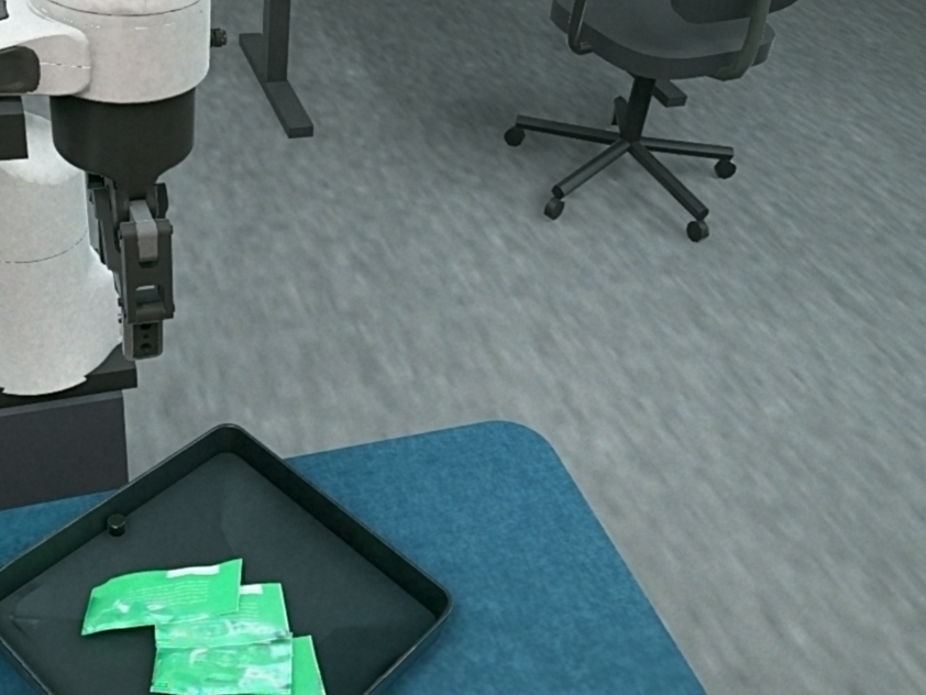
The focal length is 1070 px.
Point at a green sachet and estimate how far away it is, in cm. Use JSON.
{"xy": [160, 587], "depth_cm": 84.1}
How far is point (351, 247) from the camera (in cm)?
252.3
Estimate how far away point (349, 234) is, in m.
2.566
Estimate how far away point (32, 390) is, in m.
0.987
